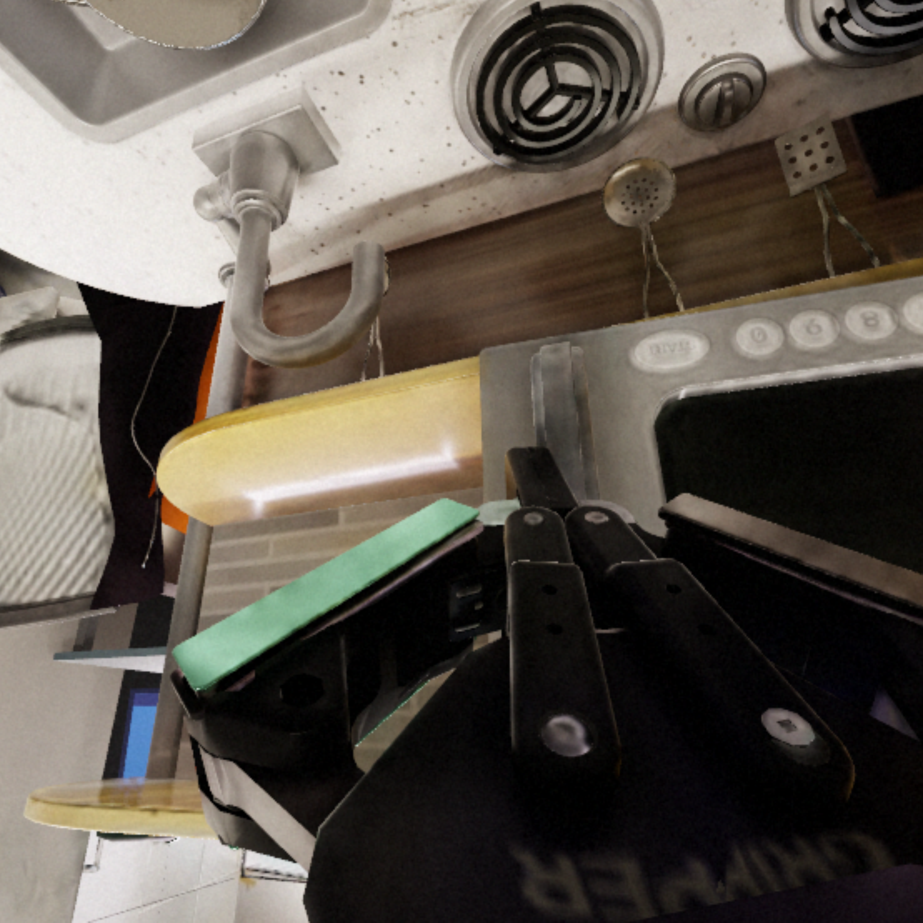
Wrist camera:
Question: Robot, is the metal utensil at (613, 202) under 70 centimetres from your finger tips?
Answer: Yes

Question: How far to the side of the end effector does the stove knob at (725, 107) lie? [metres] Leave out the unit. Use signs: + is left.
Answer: -0.169

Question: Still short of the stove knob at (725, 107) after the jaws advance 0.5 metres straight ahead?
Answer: No

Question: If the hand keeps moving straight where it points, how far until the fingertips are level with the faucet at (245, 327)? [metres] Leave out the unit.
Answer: 0.214

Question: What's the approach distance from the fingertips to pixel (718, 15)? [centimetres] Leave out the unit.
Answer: 27.8

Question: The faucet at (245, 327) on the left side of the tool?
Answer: Yes

